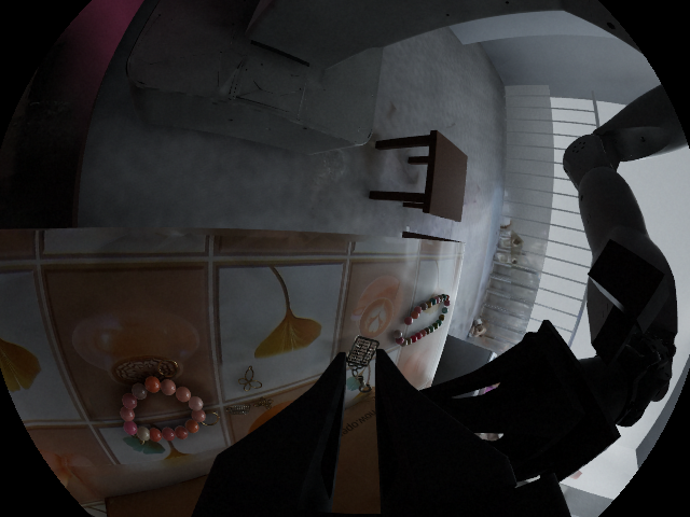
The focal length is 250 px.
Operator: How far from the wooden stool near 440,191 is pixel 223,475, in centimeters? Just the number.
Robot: 78.7
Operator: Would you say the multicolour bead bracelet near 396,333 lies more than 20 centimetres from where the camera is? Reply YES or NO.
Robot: YES.
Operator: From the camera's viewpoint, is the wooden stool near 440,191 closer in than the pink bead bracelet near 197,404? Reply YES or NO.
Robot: NO.
